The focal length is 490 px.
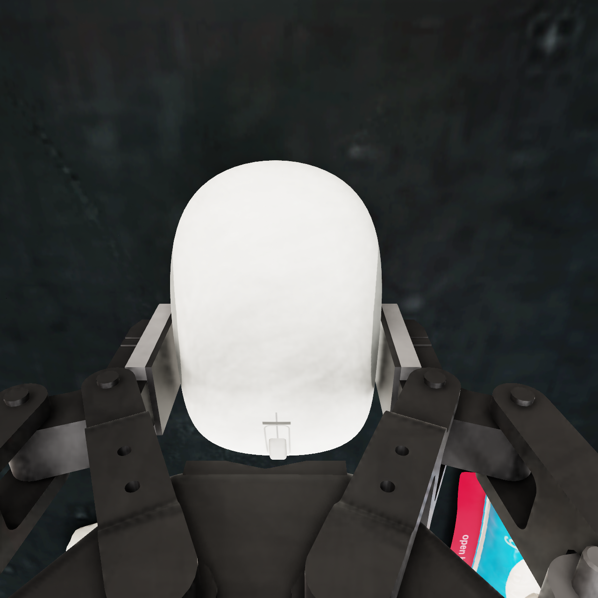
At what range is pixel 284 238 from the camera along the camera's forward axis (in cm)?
12.3

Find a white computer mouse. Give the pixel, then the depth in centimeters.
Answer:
(276, 309), 12.3 centimeters

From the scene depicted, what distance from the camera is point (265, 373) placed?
0.129 m

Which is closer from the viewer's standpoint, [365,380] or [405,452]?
[405,452]

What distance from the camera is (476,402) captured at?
0.117m

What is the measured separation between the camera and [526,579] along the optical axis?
255 mm

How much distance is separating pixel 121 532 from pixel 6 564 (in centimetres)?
4.9

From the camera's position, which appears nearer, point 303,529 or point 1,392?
point 303,529

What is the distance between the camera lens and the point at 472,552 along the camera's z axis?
0.281 metres

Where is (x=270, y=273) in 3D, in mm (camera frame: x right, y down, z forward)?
(-7, -6, 123)

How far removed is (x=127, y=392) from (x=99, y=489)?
33 mm

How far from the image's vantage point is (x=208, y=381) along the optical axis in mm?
133

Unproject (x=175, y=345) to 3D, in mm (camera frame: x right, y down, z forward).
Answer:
(-34, 13, 138)

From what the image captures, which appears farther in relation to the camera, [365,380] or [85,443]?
[365,380]

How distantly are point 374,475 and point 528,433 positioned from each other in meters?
0.037

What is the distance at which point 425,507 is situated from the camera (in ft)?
0.324

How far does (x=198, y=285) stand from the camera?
125 mm

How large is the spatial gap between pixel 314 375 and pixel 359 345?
0.56 inches
